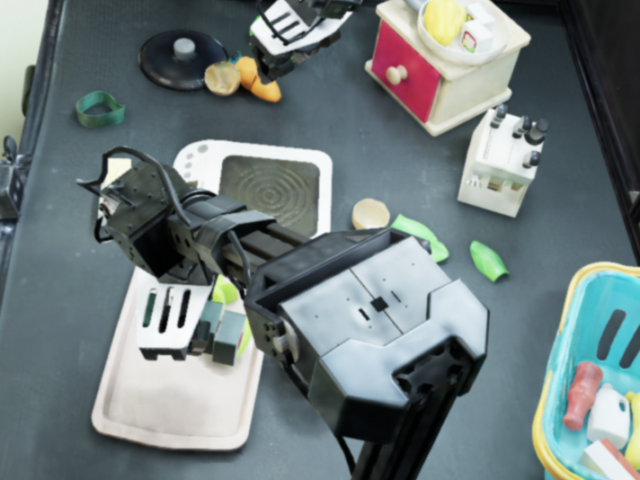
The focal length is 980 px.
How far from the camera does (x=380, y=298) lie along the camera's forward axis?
51.6cm

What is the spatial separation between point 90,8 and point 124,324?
0.504 m

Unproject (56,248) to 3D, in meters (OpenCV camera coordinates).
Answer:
(-0.283, 0.008, 1.093)

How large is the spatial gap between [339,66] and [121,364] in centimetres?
52.1

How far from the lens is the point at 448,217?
3.881 feet

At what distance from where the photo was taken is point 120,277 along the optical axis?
3.543ft

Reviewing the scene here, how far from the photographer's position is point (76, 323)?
104.1 cm

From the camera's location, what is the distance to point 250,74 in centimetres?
124.5

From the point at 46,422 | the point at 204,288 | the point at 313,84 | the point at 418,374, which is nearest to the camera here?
the point at 418,374

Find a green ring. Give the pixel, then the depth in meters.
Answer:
(108,120), 1.199 meters

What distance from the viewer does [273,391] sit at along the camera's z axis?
101.9 centimetres

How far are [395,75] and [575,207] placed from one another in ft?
0.931

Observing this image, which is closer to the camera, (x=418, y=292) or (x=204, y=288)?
(x=418, y=292)

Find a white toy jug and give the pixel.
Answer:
(600, 427)

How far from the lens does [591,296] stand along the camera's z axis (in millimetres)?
1007

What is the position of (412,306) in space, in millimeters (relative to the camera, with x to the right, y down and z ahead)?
(49, 35, 516)

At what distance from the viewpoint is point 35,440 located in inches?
37.89

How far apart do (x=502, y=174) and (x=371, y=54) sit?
0.316 metres

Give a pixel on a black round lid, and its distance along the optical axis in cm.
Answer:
(175,62), 126.8 cm

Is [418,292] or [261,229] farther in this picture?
[261,229]
